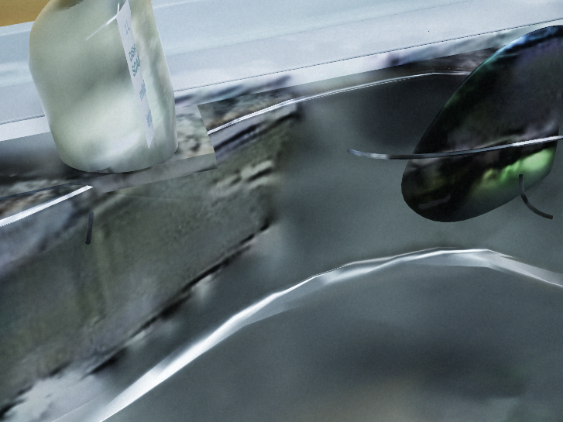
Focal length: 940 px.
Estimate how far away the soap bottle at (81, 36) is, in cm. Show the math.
Physical size ≈ 9.1 cm
Endpoints: (28, 51), (154, 17)
Size in pixels = √((154 − 28)² + (51 − 17)²) = 131 px
Depth = focal length × physical size / size in pixels = 940 × 9.1 / 131 = 65.3 cm
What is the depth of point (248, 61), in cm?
78.8
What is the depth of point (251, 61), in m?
0.787
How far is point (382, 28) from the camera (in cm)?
83.0
